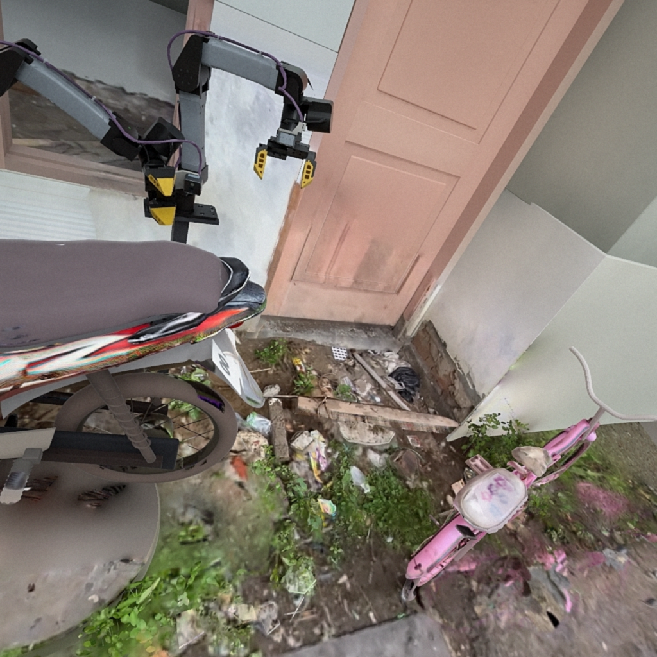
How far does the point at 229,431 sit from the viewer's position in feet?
4.164

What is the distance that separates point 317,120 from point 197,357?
2.135 ft

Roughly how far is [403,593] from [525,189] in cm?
170.7

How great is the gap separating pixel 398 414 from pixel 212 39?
1580 millimetres

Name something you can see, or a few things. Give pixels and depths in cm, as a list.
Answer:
- scooter seat [186, 280]: 84.1 cm
- black plastic bag [410, 376]: 229.8 cm
- wooden plank [328, 410]: 183.9 cm
- pink bicycle [480, 516]: 125.5 cm
- wooden stick [394, 398]: 210.8 cm

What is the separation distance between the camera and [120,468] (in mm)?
1319

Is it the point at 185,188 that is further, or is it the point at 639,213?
the point at 639,213

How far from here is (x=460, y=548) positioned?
4.792ft

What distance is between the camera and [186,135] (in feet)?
3.562

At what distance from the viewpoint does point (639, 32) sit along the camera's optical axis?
4.719ft

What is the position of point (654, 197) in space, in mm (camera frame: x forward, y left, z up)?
(1368, -1077, 432)

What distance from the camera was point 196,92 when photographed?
1.006 meters

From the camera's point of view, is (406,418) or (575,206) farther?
(406,418)

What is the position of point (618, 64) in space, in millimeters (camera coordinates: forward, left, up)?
(1494, -1049, 954)

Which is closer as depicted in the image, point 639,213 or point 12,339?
point 12,339

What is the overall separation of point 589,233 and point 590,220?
48 mm

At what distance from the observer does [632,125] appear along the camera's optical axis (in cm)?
143.9

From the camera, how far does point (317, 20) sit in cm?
124.1
